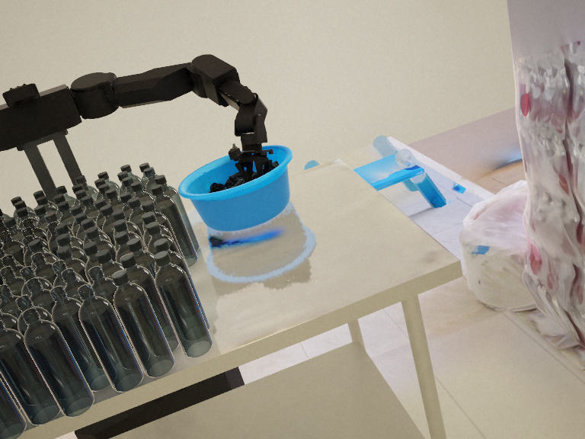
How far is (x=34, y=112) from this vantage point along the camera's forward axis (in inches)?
70.84

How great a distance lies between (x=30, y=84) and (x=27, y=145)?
279 mm

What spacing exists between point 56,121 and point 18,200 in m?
0.28

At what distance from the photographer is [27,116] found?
1.79 meters

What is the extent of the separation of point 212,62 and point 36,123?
0.56 metres

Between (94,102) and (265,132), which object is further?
(94,102)

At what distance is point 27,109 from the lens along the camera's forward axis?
178.8 centimetres

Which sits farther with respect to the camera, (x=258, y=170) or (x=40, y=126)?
(x=40, y=126)

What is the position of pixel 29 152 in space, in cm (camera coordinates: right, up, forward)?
(-85.0, 21.5, 194.6)

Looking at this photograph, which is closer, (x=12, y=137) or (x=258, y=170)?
(x=258, y=170)

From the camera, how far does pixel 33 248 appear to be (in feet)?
4.38

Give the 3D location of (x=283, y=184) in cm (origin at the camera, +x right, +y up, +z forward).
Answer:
(-2.4, 9.8, 167.3)

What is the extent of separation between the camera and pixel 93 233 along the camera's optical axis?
51.80 inches

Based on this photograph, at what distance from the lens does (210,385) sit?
2176mm

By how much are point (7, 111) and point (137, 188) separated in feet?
1.81

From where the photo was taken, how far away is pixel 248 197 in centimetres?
160.0

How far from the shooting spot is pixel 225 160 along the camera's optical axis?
6.101 feet
